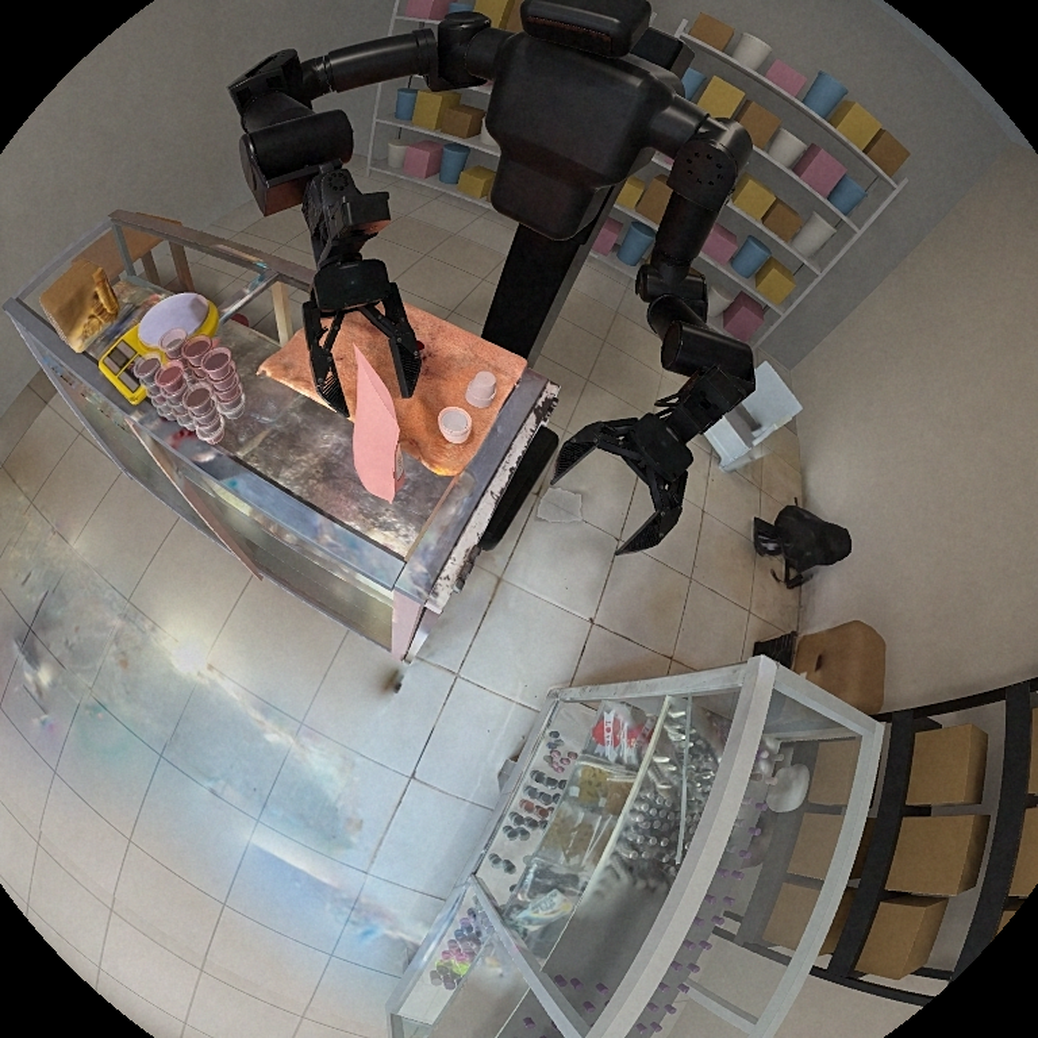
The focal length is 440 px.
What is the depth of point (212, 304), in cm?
59.7
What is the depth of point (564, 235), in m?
0.654
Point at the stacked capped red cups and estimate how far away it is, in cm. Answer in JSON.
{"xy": [207, 404], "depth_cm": 46.3}
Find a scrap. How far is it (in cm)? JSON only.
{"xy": [553, 510], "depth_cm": 179.2}
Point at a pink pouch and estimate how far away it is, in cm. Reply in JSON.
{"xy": [380, 427], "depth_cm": 43.2}
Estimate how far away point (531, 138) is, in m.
0.487
